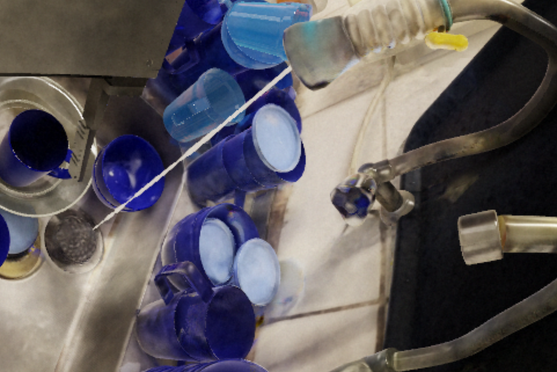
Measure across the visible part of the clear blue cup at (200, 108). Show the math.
Physical size ≈ 11.8 cm
Edge pixels: (170, 134), (234, 80)
Size in the image = √((234 - 170)² + (134 - 80)²) = 84 px
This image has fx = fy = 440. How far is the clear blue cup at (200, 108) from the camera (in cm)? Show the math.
Depth = focal length × physical size / size in the image = 440 × 11.8 / 84 = 61.8 cm
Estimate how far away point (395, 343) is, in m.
0.392
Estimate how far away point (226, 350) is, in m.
0.453
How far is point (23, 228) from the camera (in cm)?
50.2
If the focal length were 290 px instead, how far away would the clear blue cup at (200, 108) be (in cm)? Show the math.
Depth = focal length × physical size / size in the image = 290 × 11.8 / 84 = 40.7 cm
